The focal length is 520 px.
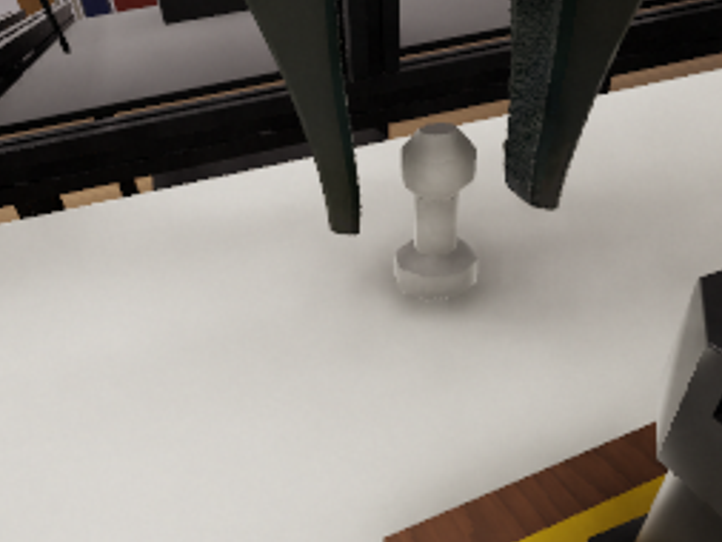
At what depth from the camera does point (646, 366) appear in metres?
0.11

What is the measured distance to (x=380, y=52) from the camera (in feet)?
1.05

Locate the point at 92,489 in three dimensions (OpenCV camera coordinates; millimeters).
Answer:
(-52, 42, 90)

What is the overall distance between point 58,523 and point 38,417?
1.22 inches

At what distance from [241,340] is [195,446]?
3.3 centimetres

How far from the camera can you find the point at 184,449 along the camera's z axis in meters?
0.10

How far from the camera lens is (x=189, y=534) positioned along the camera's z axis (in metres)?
0.08

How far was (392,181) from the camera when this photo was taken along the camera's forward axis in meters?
0.20

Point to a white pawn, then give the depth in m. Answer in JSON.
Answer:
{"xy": [426, 155], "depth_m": 0.119}

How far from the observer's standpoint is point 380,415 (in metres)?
0.10

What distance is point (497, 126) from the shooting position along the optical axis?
0.797 ft

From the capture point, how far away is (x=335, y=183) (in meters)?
0.11

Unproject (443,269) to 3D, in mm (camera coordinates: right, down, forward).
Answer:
(19, 1, 132)
